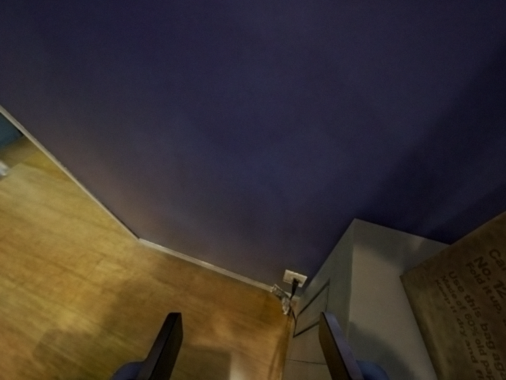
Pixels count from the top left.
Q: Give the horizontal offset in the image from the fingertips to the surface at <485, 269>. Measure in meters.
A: My estimate is 0.228 m to the right.
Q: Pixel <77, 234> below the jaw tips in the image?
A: No.
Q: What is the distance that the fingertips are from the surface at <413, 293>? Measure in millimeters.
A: It measures 282 mm.
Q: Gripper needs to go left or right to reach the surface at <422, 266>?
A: Right, I think.
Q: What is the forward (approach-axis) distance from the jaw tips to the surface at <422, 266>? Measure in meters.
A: Something like 0.122 m.
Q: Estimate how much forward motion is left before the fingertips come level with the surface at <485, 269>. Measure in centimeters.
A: Around 5.6 cm to go.
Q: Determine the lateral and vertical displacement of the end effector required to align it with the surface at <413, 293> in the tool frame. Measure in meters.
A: Move 0.230 m to the right and 0.098 m down.
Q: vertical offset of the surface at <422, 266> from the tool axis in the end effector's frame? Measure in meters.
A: You'd move 0.049 m down.
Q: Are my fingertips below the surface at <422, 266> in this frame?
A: Yes.
